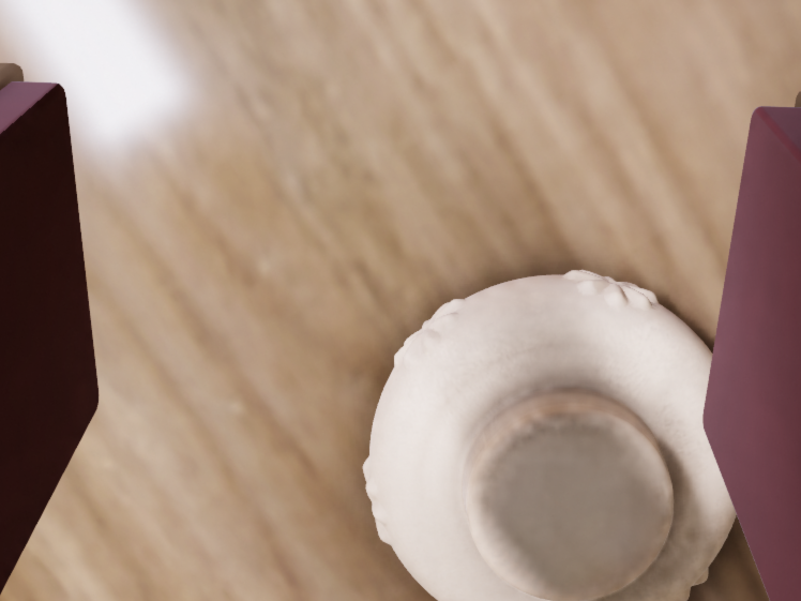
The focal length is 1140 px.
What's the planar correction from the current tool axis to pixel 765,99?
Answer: Right by 4.7 cm, down by 1.3 cm.
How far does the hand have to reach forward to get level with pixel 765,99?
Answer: 8.4 cm.
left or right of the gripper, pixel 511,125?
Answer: Right.
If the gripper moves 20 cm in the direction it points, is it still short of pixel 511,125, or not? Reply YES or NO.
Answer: NO.
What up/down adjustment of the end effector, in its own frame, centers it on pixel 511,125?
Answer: Down by 1.6 cm.
